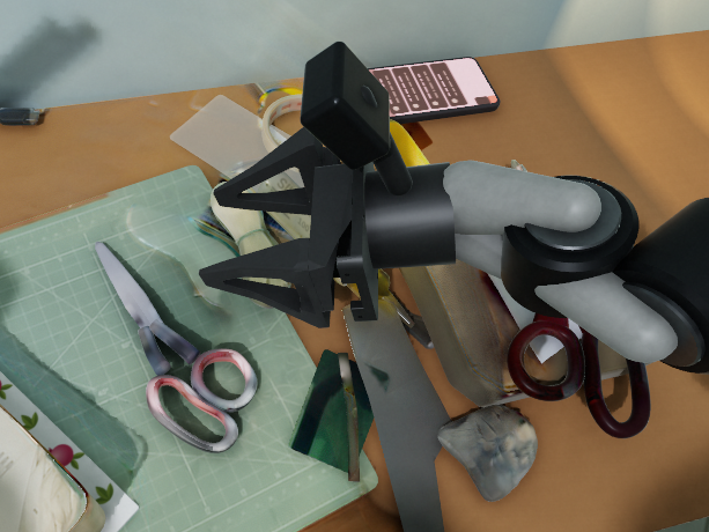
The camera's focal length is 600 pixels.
Judging by eye, the long scissors @ (580, 367) are 0.432 m from the camera.
The flat grey sheet @ (386, 370) lies at roughly 0.447 m from the camera.
Looking through the camera, the surface at (479, 428) is about 0.433 m away.
Of the two, the surface at (436, 309) and the surface at (585, 106), the farther is the surface at (585, 106).
